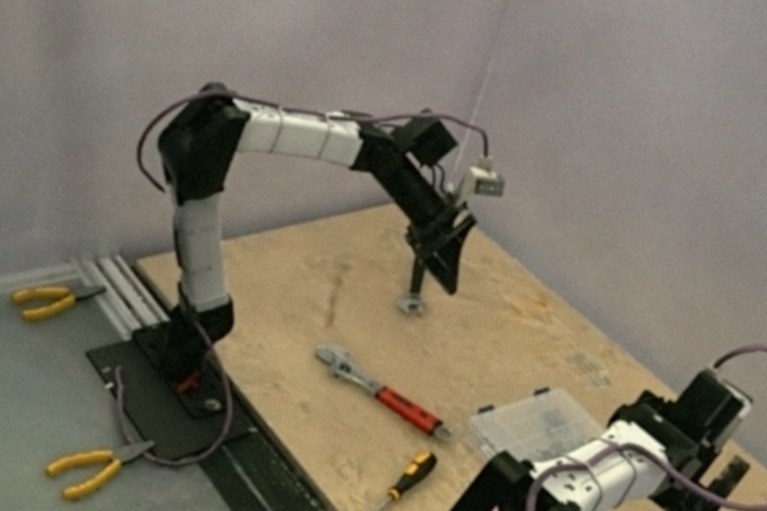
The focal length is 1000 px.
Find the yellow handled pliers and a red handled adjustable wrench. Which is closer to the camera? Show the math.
Yellow handled pliers: at (136, 449), depth: about 130.9 cm
Red handled adjustable wrench: at (391, 397), depth: about 150.0 cm
Comparison: 130.9 < 150.0
Closer to the camera: yellow handled pliers
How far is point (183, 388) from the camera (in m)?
1.415
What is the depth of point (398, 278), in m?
1.802
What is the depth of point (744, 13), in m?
1.540
